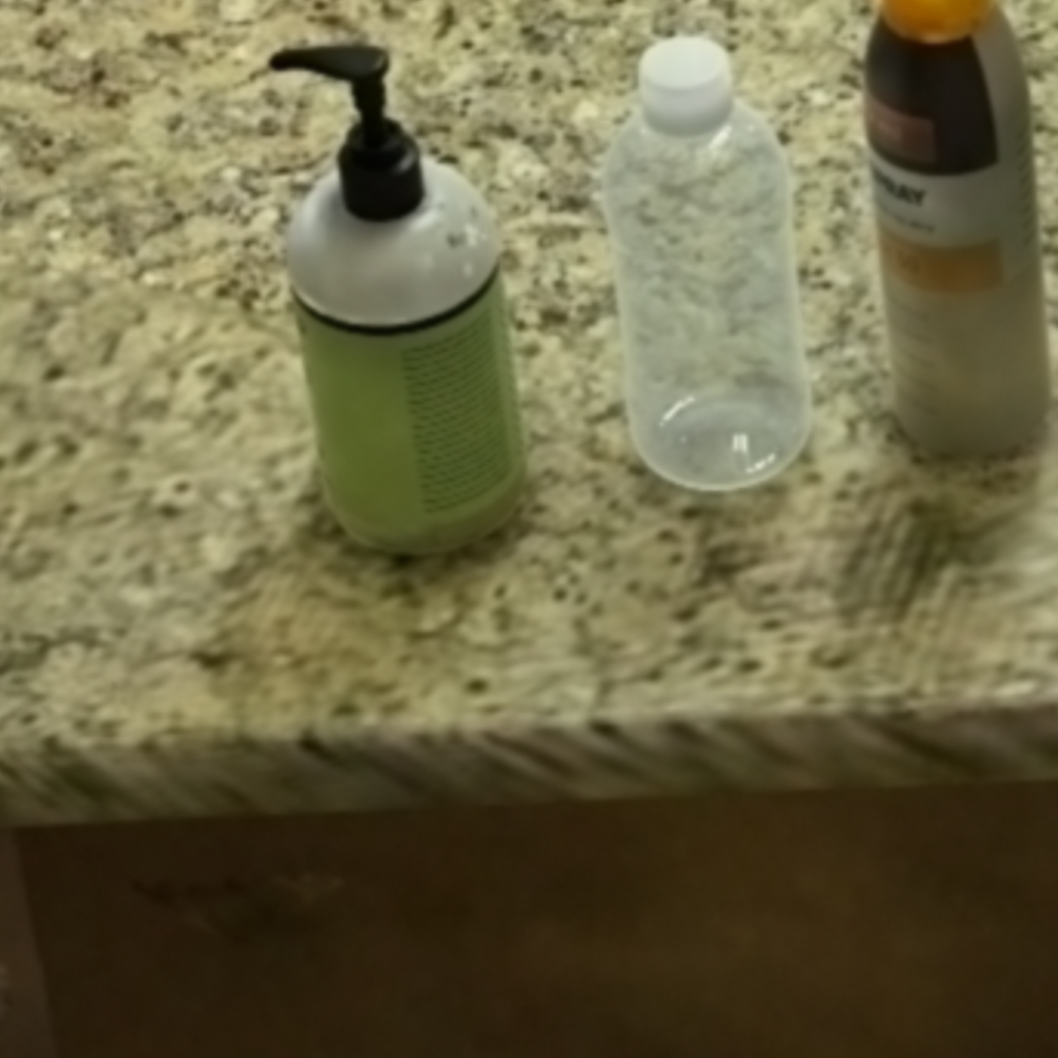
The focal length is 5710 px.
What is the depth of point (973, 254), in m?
1.801
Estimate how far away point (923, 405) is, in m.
1.849
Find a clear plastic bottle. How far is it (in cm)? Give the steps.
Location: (741, 350)
Opposite edges: (617, 305), (798, 288)
Span in pixels = sqrt((798 - 617)^2 + (305 - 288)^2) = 182 px
Actual span ≈ 5.8 cm
Depth = focal length * actual span / span in pixels = 5710 * 5.8 / 182 = 182.0 cm
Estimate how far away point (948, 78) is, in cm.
176.0
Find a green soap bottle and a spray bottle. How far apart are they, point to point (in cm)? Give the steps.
Green soap bottle: at (402, 282), depth ≈ 177.3 cm
Spray bottle: at (973, 368), depth ≈ 183.2 cm
Offset across the image ≈ 18.4 cm
Depth offset = 183.2 - 177.3 = 5.9 cm
Total distance = sqrt(offset across the image^2 + depth offset^2) = sqrt(18.4^2 + 5.9^2) = 19.3 cm
